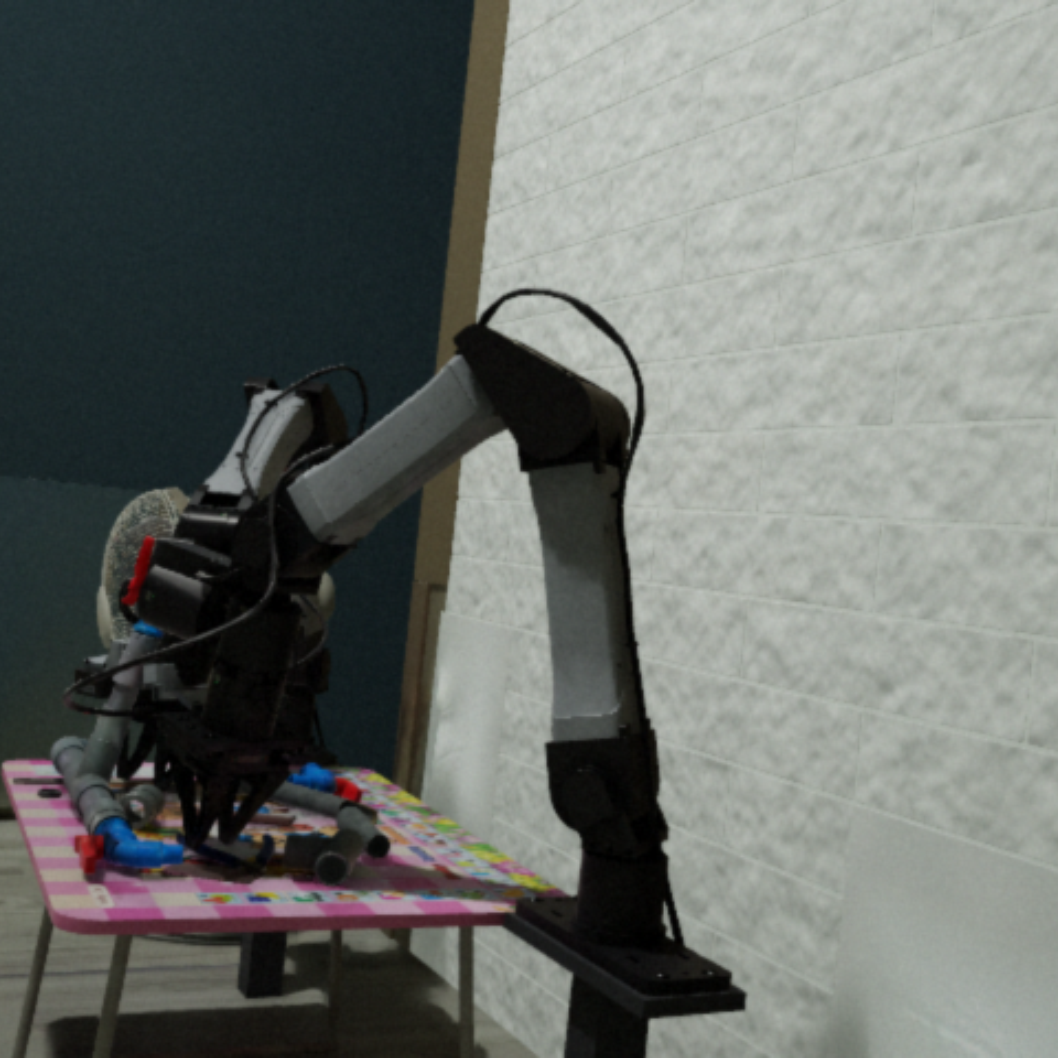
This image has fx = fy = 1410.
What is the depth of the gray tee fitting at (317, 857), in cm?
111.7
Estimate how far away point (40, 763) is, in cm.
145.6
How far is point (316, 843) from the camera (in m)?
1.12
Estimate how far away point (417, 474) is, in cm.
106.0
